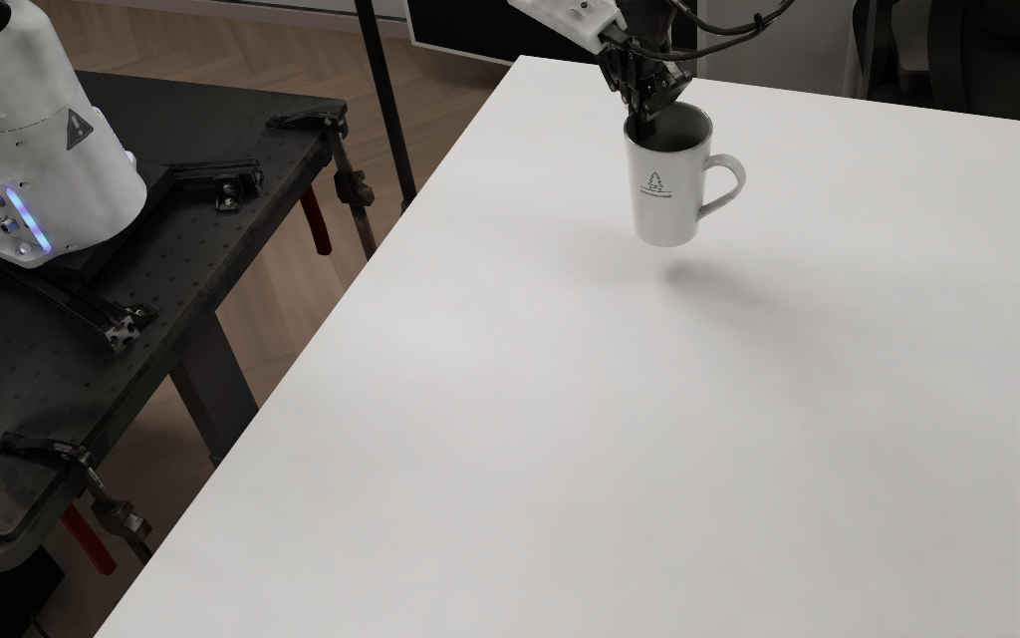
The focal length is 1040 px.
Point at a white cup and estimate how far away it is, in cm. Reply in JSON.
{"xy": [674, 147], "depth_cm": 104.7}
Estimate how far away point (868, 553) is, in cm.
84.7
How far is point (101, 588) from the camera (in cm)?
178.6
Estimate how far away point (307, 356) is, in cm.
108.1
